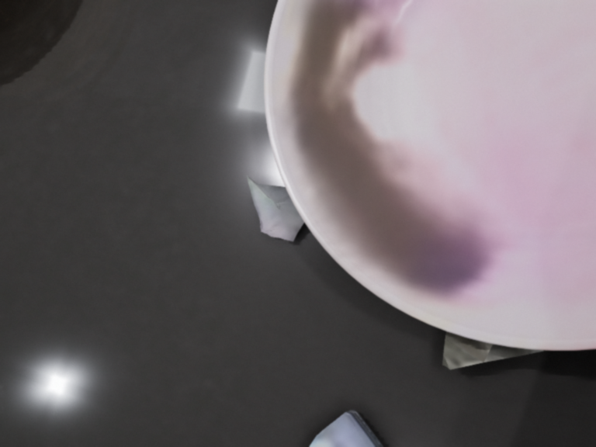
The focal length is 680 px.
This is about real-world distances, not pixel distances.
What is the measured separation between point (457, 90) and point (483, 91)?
0.40 inches

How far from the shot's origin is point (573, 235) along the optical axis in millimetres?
251

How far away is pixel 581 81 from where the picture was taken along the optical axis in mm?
260

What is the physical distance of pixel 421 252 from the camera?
25.5cm

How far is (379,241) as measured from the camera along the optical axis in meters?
0.257

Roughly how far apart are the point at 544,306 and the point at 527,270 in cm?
1.8

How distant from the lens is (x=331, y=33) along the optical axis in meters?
0.282

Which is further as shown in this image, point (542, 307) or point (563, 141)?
point (563, 141)

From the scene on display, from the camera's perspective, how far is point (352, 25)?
284 mm

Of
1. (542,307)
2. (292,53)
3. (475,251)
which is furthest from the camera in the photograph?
(292,53)

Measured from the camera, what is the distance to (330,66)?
28.1 cm

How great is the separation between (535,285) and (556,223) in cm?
3.0

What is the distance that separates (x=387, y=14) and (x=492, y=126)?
66mm

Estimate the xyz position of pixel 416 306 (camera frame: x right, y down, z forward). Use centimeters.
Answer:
(4.2, 2.9, 23.9)

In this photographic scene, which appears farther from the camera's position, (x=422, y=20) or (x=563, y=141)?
(x=422, y=20)

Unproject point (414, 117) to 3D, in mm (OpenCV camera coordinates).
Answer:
(48, -44, 281)

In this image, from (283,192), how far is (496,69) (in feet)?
0.328

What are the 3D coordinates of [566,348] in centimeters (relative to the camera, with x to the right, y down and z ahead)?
(8.7, 4.1, 21.9)

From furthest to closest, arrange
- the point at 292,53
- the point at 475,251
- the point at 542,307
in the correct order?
the point at 292,53 > the point at 475,251 > the point at 542,307

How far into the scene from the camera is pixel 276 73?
273 millimetres

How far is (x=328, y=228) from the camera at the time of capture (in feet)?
0.840

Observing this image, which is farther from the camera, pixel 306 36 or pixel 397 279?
pixel 306 36

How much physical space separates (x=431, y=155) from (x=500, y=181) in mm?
29
